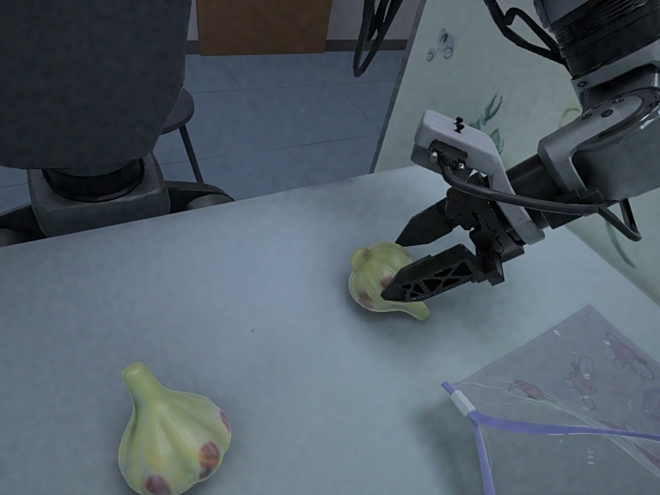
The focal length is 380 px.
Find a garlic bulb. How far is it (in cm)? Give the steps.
Pixel: (159, 455)
Edge pixels: (126, 427), (230, 431)
Span in the image = sqrt((230 - 126)^2 + (431 - 427)^2) = 104 px
Real span ≈ 5.7 cm
Depth = focal length * real span / span in the image = 380 * 5.7 / 104 = 20.8 cm
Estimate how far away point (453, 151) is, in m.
0.24
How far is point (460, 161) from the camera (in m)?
0.24
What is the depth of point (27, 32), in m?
0.23
